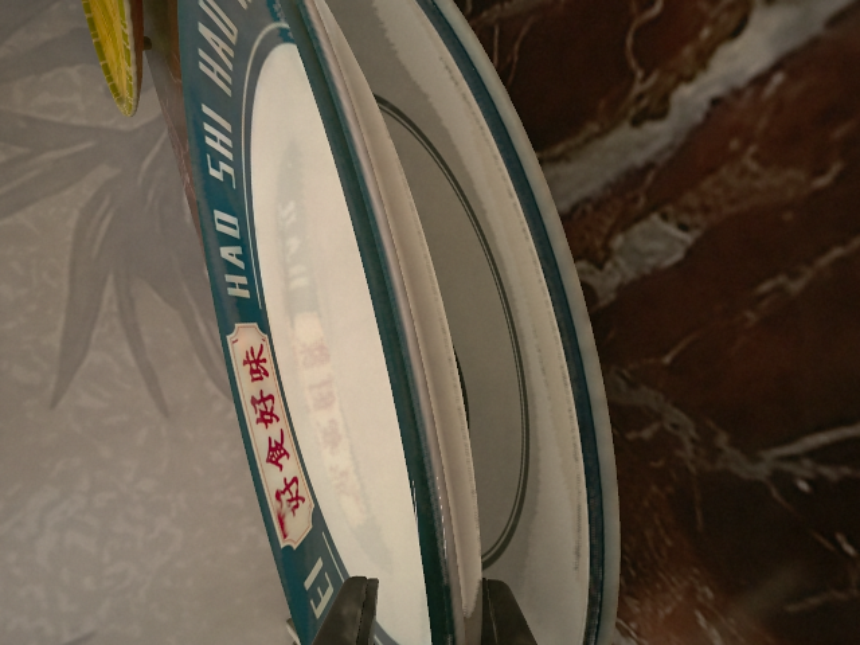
> Which way, and how far, should the hand shift sideways to be centered on the yellow round plate at <113, 53>? (in inches)
left by 8.1 in
> Up or down from the gripper's aim in the wrist cam: how far to the yellow round plate at <113, 53>? (in inches)
up by 2.3 in
> If we only count the gripper's forward direction, how far is the yellow round plate at <113, 53> from the fingertips? (in inches)
about 13.9 in
